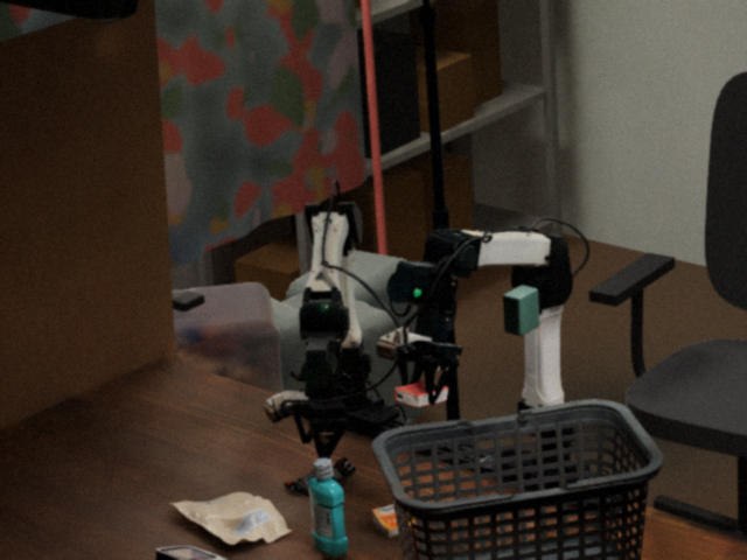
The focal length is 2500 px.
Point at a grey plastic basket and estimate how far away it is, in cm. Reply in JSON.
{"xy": [633, 480], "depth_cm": 392.8}
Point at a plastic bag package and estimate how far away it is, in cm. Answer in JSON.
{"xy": [231, 513], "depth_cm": 444.2}
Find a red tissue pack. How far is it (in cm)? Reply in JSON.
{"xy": [406, 394], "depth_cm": 415.7}
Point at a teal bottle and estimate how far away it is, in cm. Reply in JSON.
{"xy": [328, 523], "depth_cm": 428.9}
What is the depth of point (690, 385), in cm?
553.5
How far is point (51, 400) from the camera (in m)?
4.98
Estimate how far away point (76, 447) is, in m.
4.79
